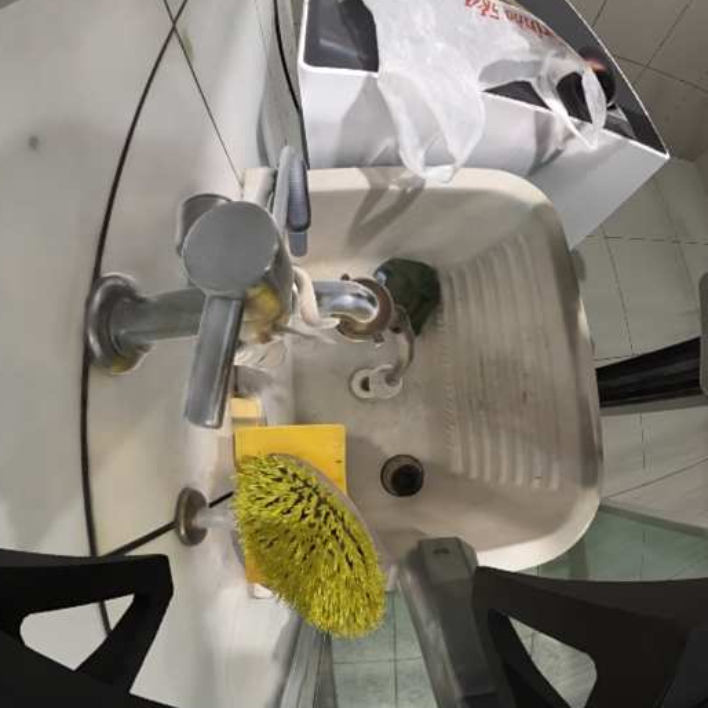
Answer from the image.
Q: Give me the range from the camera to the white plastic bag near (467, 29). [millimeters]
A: Estimated at 281mm.
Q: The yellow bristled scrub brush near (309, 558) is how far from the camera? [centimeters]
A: The yellow bristled scrub brush near (309, 558) sits about 19.8cm away.
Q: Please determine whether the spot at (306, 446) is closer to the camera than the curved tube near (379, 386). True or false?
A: True
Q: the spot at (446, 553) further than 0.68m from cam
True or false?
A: False
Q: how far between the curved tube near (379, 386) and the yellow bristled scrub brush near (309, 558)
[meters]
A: Approximately 0.150m.
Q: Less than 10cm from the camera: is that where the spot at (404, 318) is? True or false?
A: False
